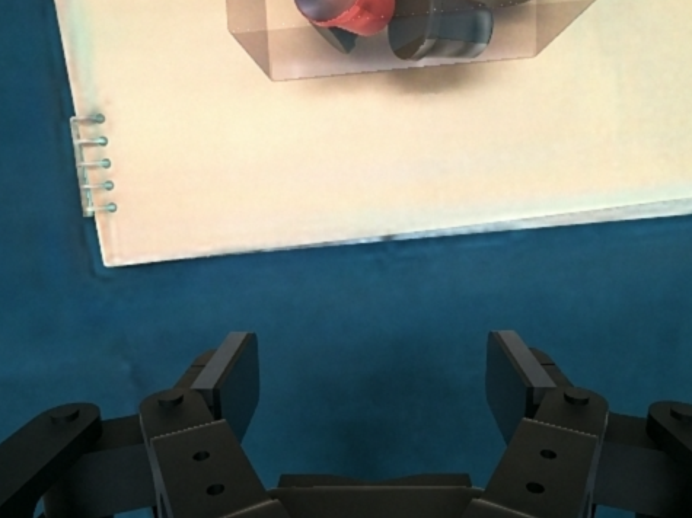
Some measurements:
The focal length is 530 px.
more distant of the surface at <516, 383> / the surface at <557, 172> - The surface at <557, 172>.
distance from the surface at <465, 76> to the surface at <456, 159> - 3.5cm.
viewer distance to the surface at <456, 159> - 22.7cm.
the surface at <602, 57> distance from the surface at <516, 383> - 16.5cm.
the surface at <465, 76> camera depth - 22.4cm.
the surface at <274, 92> range from camera - 22.9cm.
